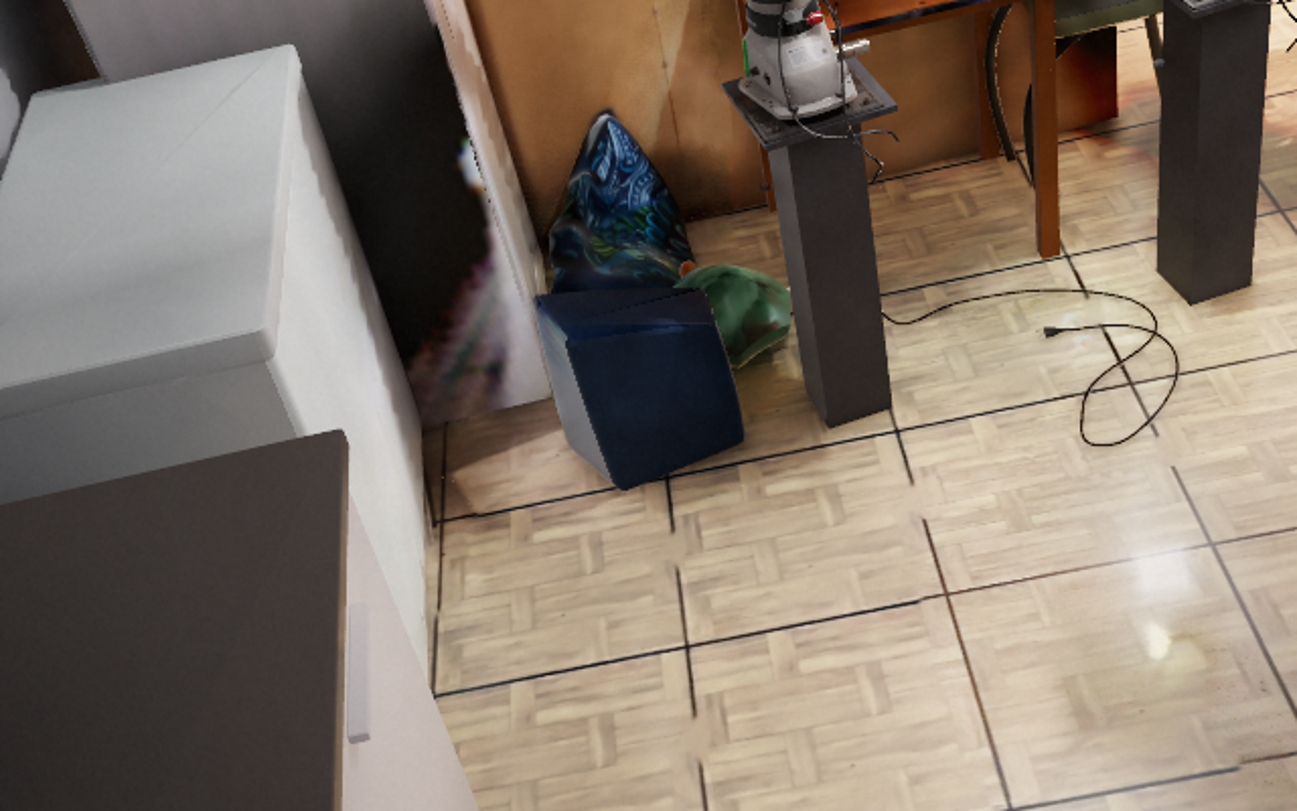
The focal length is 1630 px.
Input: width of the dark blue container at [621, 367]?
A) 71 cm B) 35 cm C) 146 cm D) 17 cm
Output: B)
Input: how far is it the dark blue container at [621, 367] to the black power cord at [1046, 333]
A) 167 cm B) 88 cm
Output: B)
